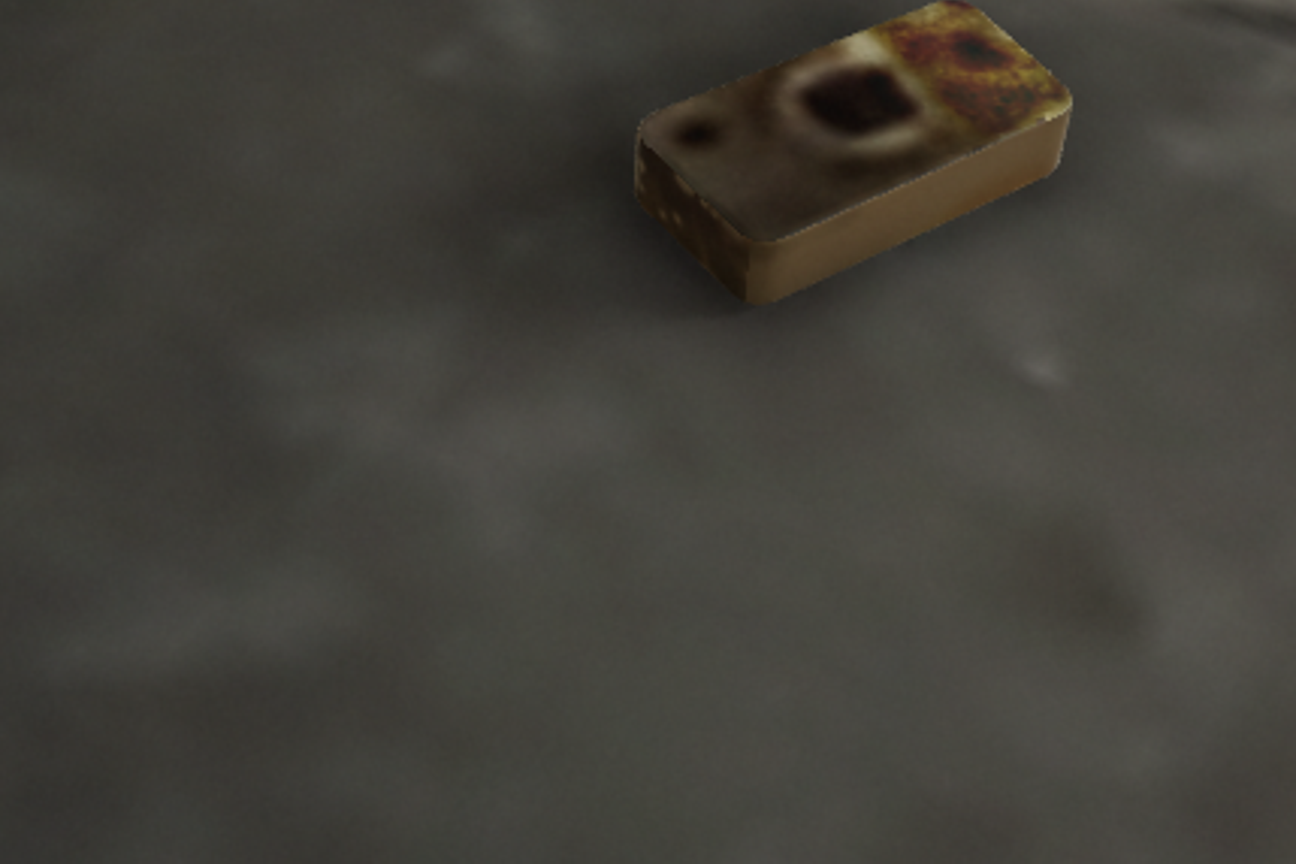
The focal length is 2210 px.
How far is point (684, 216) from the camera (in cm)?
20.3
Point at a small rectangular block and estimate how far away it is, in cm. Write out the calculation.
Pixel: (777, 167)
Edges: (664, 226), (1049, 72)
Apparent size = √((1049 − 664)² + (226 − 72)²) = 415 px
Actual size ≈ 4.1 cm
Distance from the camera = focal length × actual size ÷ apparent size = 2210 × 4.1 ÷ 415 = 21.8 cm
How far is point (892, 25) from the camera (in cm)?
21.8
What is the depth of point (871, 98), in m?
0.210
